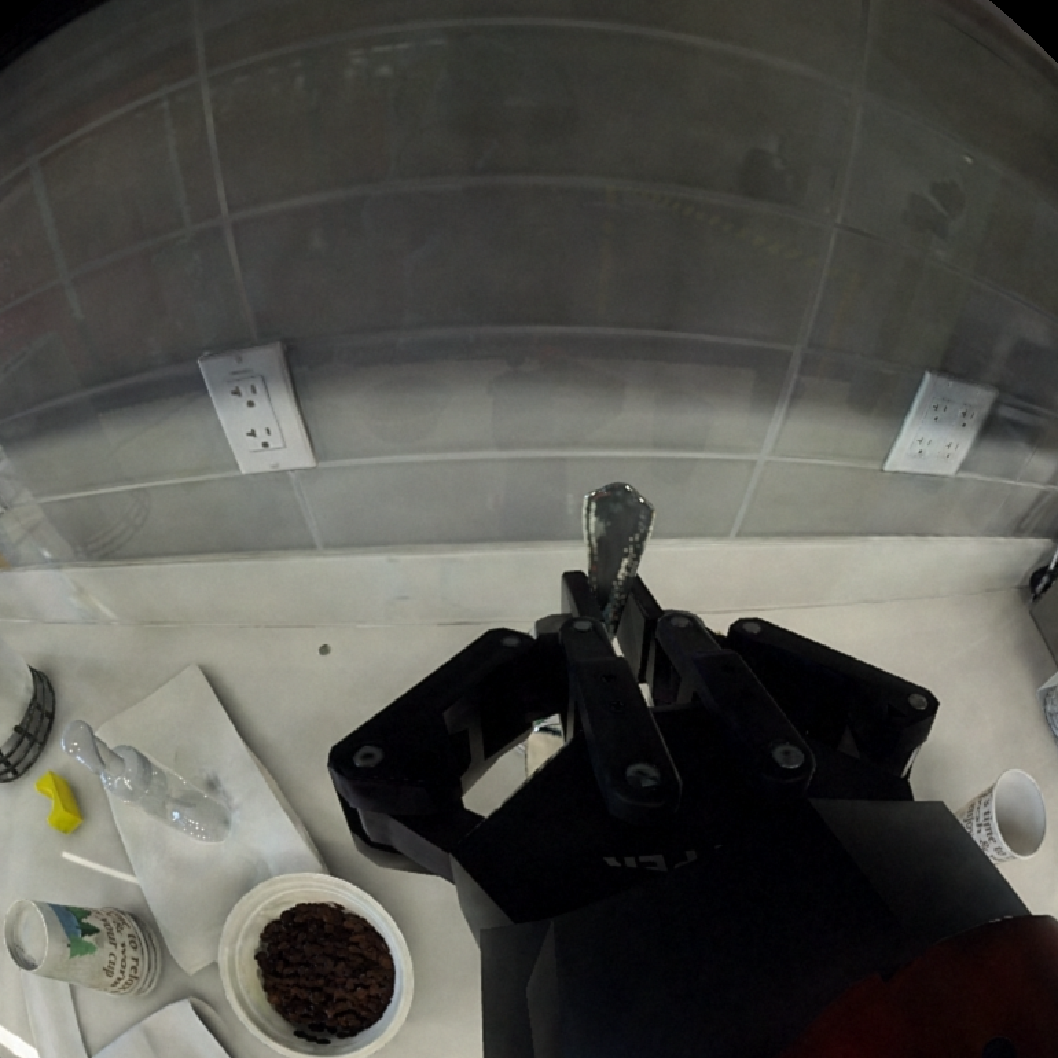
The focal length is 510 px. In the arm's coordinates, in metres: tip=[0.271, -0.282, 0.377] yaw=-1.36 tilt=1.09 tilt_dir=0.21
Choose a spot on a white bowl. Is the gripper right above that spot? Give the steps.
White bowl: pixel (253, 908)
Going straight down, the gripper lands at: (548, 817)
Gap right in the image ≈ -0.236 m
Gap up in the image ≈ -0.096 m
Image right, in the arm's axes = (cos(yaw), sin(yaw)) = (cos(-1.36), sin(-1.36)) = (0.209, -0.978)
Image up, in the arm's axes = (-sin(yaw), cos(yaw)) = (0.978, 0.209)
Move = gap right * image right + gap up * image up = -0.236 * (0.209, -0.978) + (-0.096) * (0.978, 0.209) = (-0.143, 0.211) m
Goal = tip + move = (0.271, -0.282) + (-0.143, 0.211) = (0.128, -0.071) m
Length of the move = sqrt((-0.143)^2 + 0.211^2) = 0.255 m
Lined up (within 0.02 m)? 0.255 >= 0.02, so no
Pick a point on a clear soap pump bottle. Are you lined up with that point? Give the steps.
Clear soap pump bottle: pixel (182, 800)
Going straight down, the gripper lands at: (548, 817)
Gap right in the image ≈ -0.304 m
Gap up in the image ≈ -0.018 m (measured in the arm's xy plane; from this camera angle, the point appears above the landing spot)
Image right, in the arm's axes = (cos(yaw), sin(yaw)) = (cos(-1.36), sin(-1.36)) = (0.209, -0.978)
Image up, in the arm's axes = (-sin(yaw), cos(yaw)) = (0.978, 0.209)
Move = gap right * image right + gap up * image up = -0.304 * (0.209, -0.978) + (-0.018) * (0.978, 0.209) = (-0.081, 0.294) m
Goal = tip + move = (0.271, -0.282) + (-0.081, 0.294) = (0.190, 0.012) m
Length of the move = sqrt((-0.081)^2 + 0.294^2) = 0.305 m
Lined up (within 0.02 m)? 0.305 >= 0.02, so no
